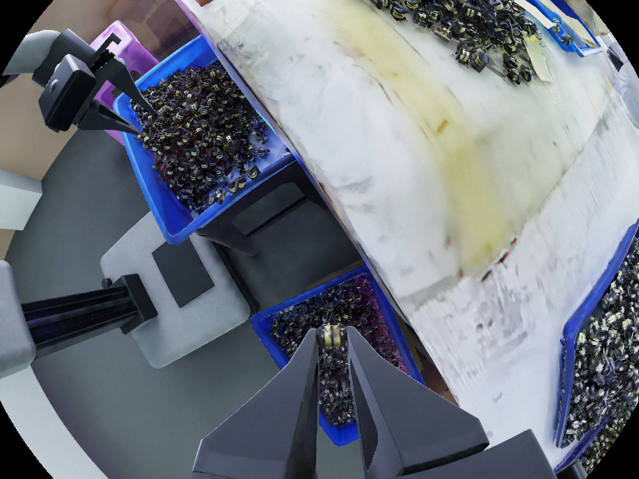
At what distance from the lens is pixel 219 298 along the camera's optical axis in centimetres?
66.0

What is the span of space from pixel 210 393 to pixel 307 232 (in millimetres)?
812

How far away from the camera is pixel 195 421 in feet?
2.744

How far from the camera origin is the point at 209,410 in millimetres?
841

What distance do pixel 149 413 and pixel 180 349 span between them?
718mm

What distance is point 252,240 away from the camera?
87.0 cm

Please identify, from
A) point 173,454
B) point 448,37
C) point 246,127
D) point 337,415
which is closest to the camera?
point 448,37

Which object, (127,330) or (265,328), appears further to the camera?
(127,330)

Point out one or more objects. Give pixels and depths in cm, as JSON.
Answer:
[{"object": "pale scrap", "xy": [537, 63], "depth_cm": 14.7}]

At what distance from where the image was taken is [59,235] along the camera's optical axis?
0.854 m

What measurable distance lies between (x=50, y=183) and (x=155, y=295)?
132.6 cm

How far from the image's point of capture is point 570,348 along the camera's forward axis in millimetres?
138

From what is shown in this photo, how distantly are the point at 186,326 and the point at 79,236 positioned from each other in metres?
0.917

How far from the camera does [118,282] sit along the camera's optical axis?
573 millimetres

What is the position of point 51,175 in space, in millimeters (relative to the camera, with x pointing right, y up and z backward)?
(-1729, 410, -865)

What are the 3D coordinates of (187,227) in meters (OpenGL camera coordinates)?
(-0.179, 0.016, -0.301)

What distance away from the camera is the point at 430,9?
13.5 cm

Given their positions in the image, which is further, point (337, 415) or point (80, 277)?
point (80, 277)
